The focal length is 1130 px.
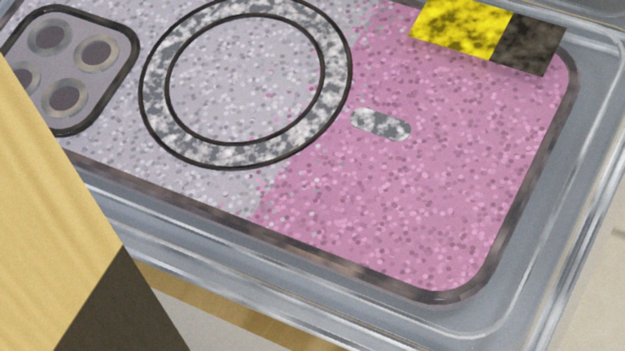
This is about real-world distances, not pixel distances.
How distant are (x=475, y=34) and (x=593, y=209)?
0.053 m

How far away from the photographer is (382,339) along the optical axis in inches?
10.12

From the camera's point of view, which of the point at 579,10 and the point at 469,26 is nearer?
the point at 469,26

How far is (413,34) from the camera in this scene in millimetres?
286

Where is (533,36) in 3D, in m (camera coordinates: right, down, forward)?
(0.055, -0.034, 0.280)

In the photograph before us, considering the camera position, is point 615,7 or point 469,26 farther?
point 615,7

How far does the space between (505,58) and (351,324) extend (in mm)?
76

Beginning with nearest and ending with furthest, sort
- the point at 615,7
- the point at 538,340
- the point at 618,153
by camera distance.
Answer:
the point at 538,340
the point at 618,153
the point at 615,7

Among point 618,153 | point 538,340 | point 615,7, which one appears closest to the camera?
point 538,340

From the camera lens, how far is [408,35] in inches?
11.27

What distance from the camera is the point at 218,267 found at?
27.2cm

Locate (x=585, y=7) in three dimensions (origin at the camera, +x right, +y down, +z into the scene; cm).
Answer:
(7.6, -4.7, 31.7)

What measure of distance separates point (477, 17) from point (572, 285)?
73 mm

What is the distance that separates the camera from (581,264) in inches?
10.22

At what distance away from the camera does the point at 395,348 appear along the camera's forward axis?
25.7 cm

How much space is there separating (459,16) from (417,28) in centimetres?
1.1

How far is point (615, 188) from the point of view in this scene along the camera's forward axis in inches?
10.61

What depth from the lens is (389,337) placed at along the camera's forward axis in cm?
25.6

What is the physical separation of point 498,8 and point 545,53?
0.060 ft

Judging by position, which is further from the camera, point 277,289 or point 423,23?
point 423,23

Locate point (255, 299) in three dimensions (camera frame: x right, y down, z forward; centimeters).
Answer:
(-1.4, 2.9, 26.9)

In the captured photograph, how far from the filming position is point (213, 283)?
0.271 m

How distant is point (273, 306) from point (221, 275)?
0.052ft
